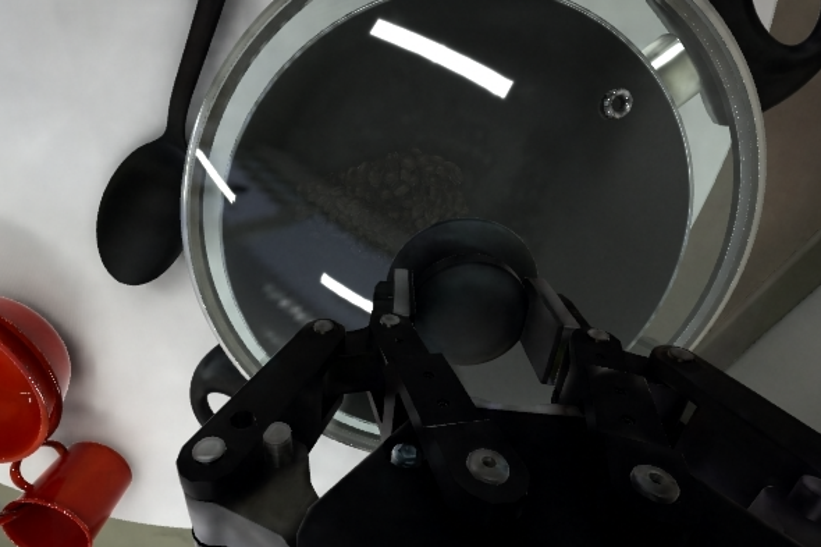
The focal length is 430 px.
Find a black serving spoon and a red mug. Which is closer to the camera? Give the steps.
Black serving spoon: at (137, 185), depth ≈ 32.7 cm
Red mug: at (53, 528), depth ≈ 44.1 cm
Compare the depths: 32.7 < 44.1
Answer: black serving spoon
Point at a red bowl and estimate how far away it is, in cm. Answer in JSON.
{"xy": [21, 326], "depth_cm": 34.7}
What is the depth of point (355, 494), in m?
0.074
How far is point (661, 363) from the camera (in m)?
0.109
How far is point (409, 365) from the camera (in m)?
0.096
